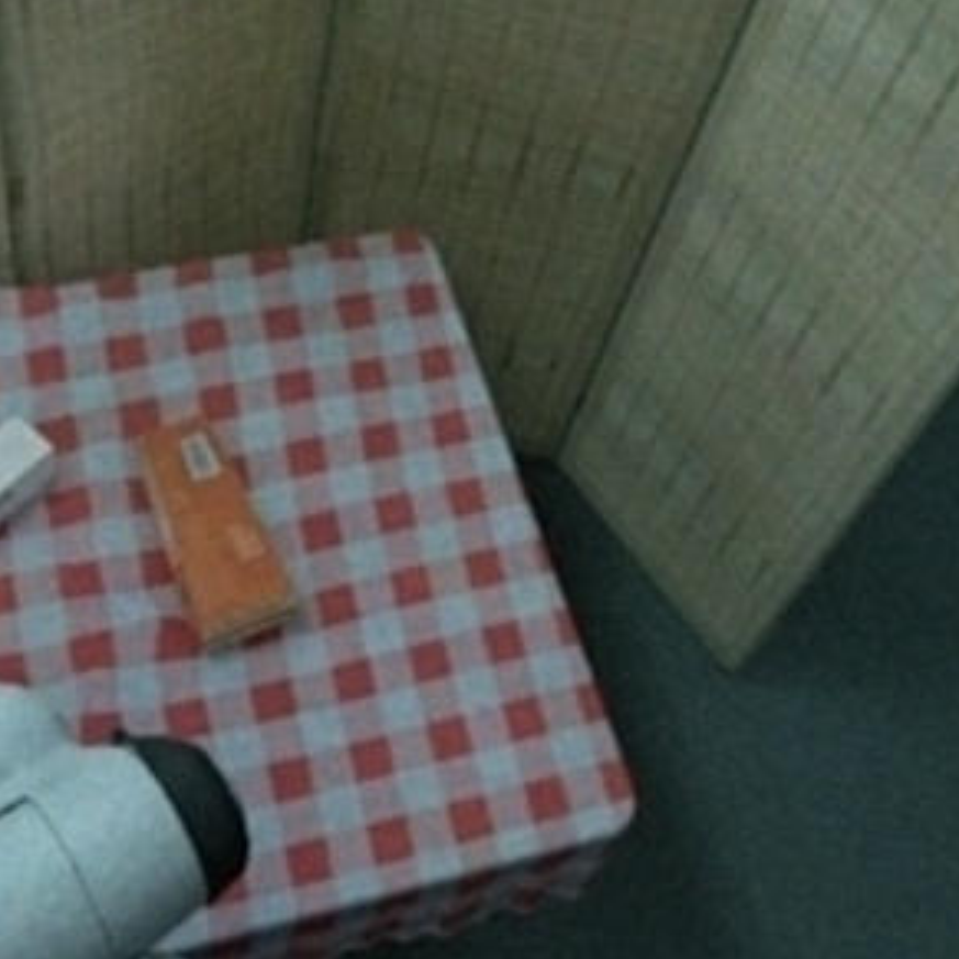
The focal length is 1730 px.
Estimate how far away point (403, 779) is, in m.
1.76
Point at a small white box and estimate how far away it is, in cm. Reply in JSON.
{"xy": [18, 466], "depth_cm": 182.6}
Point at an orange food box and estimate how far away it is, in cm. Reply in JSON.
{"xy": [212, 545], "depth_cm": 180.9}
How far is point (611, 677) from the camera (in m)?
2.67
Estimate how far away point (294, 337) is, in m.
2.06
